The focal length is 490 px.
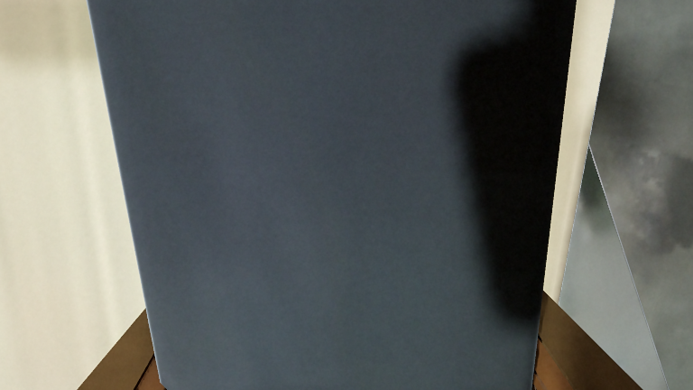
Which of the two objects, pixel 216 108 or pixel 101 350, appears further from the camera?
pixel 101 350

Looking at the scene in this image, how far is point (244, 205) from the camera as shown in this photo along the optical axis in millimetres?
41

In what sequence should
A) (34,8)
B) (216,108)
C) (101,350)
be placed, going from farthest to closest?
(101,350), (34,8), (216,108)

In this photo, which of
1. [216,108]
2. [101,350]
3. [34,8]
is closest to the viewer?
[216,108]

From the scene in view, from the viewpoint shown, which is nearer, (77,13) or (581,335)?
(581,335)

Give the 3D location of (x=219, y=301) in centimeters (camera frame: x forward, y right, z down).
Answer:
(4.4, -1.1, 1.0)

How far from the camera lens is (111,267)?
5.54 inches

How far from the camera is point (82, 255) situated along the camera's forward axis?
140 mm

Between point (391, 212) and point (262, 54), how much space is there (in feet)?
0.05

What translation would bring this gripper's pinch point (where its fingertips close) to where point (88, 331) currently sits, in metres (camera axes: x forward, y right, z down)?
(0.084, -0.078, 0.022)

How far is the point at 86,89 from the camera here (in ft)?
0.41

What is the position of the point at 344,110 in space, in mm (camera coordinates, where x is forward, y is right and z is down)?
(38, 0, -7)

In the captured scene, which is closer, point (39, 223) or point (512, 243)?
point (512, 243)

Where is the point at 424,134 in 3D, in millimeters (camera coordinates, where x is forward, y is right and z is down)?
(39, 6, -5)

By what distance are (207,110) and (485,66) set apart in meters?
0.02

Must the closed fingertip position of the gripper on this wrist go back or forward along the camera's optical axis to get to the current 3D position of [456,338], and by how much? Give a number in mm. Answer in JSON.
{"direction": "back", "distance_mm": 19}

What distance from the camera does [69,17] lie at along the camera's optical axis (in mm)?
120

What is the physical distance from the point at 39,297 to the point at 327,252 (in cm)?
13.7

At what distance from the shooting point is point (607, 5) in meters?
0.12

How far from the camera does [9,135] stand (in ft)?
0.42

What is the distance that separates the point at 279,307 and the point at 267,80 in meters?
0.02

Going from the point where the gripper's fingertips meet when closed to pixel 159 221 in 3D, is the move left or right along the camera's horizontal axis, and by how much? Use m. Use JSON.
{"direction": "left", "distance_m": 0.016}

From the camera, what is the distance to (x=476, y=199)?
0.04 metres

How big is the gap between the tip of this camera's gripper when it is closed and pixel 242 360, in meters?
0.02

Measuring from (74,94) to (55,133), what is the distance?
0.040 feet

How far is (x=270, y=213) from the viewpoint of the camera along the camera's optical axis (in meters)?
0.04
